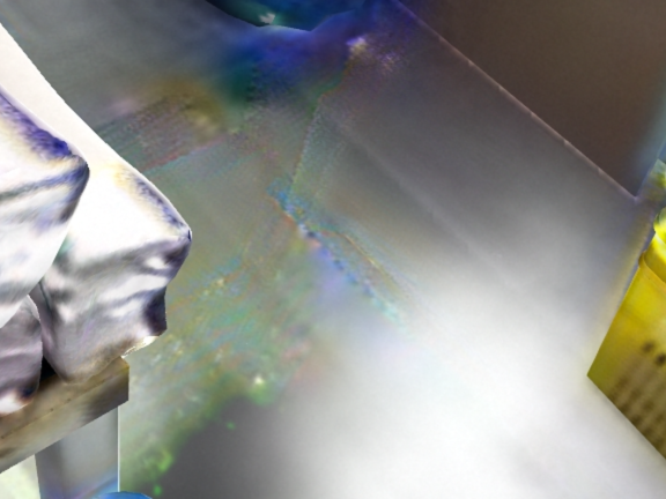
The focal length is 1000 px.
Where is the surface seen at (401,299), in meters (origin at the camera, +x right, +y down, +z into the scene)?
(0.098, 0.072, 1.441)

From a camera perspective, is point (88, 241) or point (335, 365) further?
point (335, 365)

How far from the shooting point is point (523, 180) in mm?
1640

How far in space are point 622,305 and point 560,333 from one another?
189 millimetres

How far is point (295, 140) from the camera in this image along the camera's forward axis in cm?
161.4

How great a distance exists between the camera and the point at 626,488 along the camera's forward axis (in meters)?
1.305

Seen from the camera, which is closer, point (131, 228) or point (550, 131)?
point (131, 228)

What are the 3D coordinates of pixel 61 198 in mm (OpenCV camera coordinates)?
(-94, -18, 347)

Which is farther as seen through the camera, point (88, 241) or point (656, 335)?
point (656, 335)

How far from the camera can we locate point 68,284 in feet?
1.274

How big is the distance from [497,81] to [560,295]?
0.456 m

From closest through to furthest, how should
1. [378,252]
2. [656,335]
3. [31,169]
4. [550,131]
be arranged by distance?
[31,169] → [656,335] → [378,252] → [550,131]

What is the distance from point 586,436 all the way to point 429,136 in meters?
0.572

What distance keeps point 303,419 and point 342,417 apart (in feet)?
0.170

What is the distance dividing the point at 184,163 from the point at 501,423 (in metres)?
0.615

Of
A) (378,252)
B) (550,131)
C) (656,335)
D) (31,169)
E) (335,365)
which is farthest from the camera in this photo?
(550,131)

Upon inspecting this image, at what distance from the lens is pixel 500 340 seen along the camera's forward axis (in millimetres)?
1424

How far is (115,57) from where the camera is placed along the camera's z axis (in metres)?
1.670

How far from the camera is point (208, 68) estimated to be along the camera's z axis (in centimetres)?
169.0

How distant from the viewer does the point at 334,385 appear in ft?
4.364

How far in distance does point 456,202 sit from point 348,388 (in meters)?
0.400

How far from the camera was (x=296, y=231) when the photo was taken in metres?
1.490

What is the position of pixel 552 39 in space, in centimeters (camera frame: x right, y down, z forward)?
(35.7, -34.3, 165.0)
